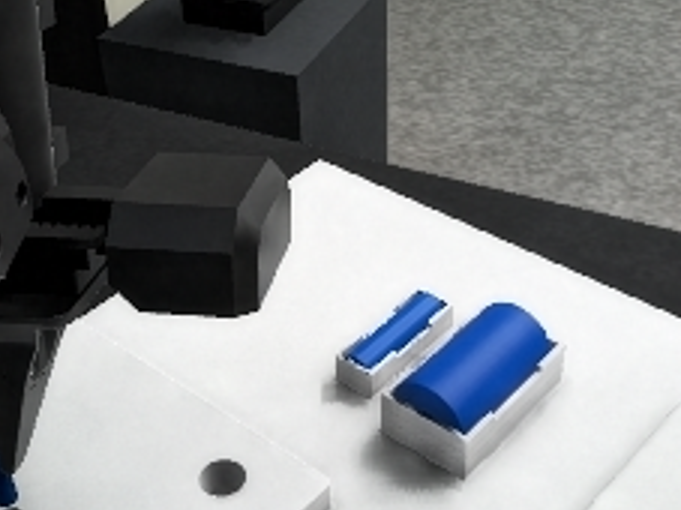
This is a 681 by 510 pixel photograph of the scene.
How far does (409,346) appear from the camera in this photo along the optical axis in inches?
17.41

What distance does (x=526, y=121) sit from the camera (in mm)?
2234

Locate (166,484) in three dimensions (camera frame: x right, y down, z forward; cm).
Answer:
(-6.1, 8.0, 38.4)

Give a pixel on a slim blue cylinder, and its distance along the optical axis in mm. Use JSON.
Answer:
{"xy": [406, 319], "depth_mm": 447}

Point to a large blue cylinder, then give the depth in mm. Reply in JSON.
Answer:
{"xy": [457, 379], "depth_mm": 395}

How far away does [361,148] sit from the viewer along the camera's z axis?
78.7 centimetres

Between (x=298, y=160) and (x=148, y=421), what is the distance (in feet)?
0.696

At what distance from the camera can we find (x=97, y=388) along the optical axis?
0.423 metres

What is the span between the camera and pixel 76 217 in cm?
31.1

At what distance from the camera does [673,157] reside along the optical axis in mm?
2114

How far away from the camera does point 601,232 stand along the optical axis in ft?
1.723

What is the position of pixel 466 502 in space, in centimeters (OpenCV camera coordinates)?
(4.5, 8.8, 39.1)

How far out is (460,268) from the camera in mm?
497
